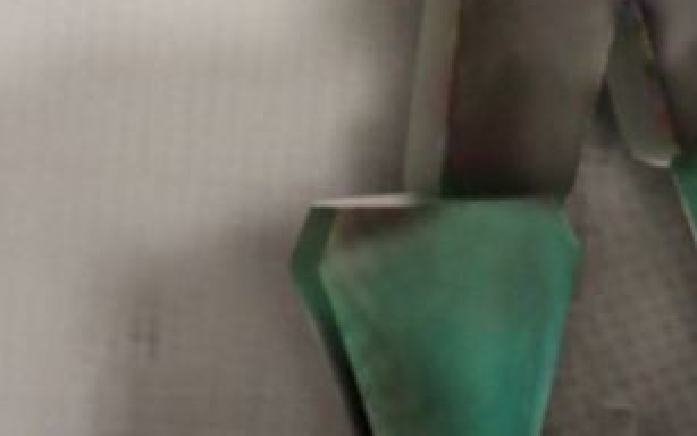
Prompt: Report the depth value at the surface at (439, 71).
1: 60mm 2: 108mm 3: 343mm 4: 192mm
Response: 2

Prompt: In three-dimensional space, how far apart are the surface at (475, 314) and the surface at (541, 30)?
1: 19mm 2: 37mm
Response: 1

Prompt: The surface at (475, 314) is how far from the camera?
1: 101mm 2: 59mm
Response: 1

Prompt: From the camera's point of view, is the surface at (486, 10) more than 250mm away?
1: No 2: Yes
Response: 1

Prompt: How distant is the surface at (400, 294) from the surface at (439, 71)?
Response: 16mm

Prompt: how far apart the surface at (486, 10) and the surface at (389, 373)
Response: 24mm

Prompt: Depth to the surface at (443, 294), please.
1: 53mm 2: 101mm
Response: 2

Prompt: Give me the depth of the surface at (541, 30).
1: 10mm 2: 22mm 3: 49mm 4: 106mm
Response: 4

